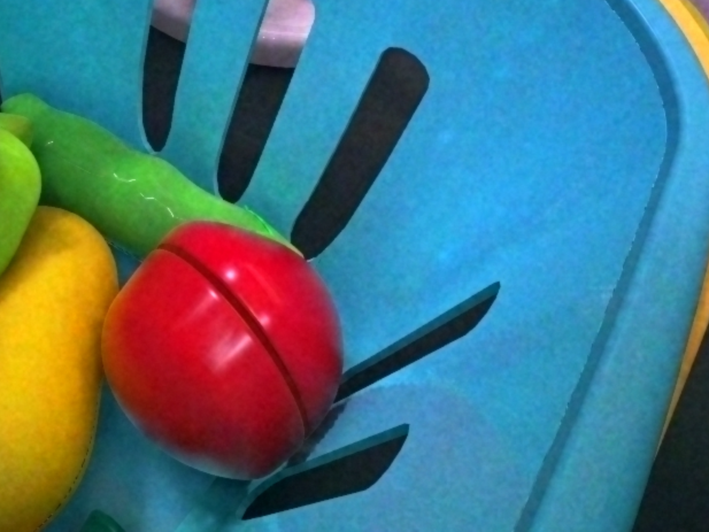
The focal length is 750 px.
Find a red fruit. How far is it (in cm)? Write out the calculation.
Location: (199, 390)
Opposite edges: (120, 290), (272, 472)
Apparent size = √((272 − 120)² + (472 − 290)²) = 237 px
Physical size ≈ 5.0 cm
Depth = focal length × physical size / apparent size = 750 × 5.0 / 237 = 15.8 cm
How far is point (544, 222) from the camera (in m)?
0.141
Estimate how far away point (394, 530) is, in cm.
9.8
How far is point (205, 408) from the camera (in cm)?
14.7
